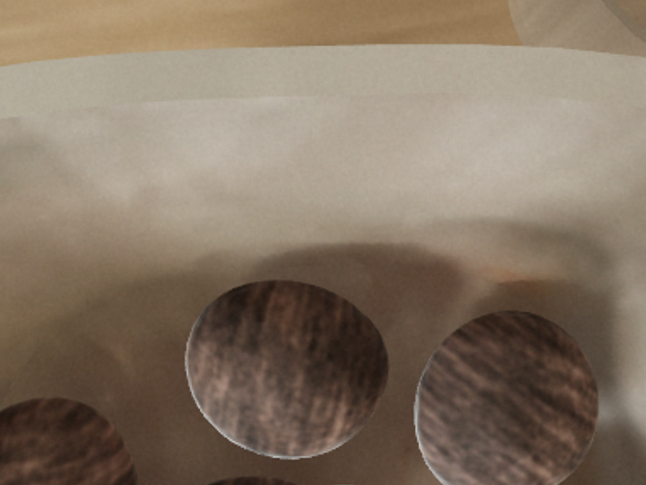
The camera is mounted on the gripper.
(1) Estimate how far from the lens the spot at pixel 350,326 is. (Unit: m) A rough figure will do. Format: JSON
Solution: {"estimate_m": 0.15}
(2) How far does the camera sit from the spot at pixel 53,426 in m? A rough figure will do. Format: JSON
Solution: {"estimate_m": 0.15}
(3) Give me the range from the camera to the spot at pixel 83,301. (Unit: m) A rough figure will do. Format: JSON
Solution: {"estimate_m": 0.17}
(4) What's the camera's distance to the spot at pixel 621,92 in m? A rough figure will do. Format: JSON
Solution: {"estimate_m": 0.09}
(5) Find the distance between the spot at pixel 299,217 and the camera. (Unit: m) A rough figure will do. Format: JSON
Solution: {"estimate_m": 0.15}
